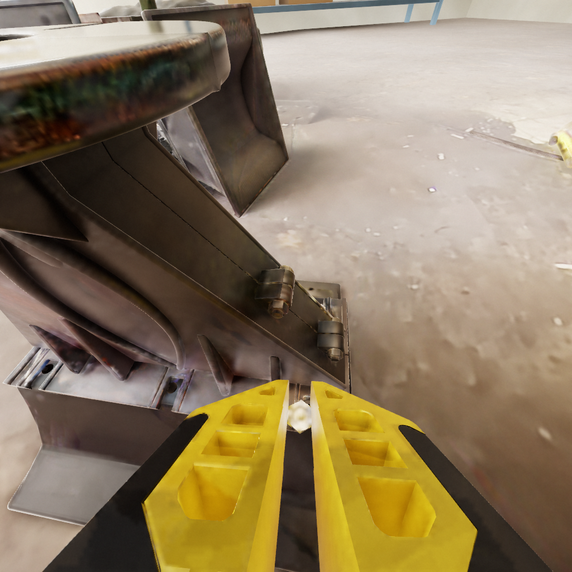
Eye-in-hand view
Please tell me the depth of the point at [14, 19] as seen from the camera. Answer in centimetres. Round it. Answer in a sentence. The point at [14, 19] appears at a camera distance of 24 centimetres.
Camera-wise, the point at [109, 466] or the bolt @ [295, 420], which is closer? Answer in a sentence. Of the point at [109, 466] and the bolt @ [295, 420], nearest the camera position is the bolt @ [295, 420].
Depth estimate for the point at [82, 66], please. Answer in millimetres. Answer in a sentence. The point at [82, 66] has a depth from the camera of 26 millimetres.
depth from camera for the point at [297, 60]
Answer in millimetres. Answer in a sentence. From where the picture was taken, the point at [297, 60] is about 1282 millimetres away.
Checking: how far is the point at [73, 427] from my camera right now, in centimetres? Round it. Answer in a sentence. The depth of the point at [73, 427] is 16 centimetres.
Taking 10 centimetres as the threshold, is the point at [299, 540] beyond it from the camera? Yes.
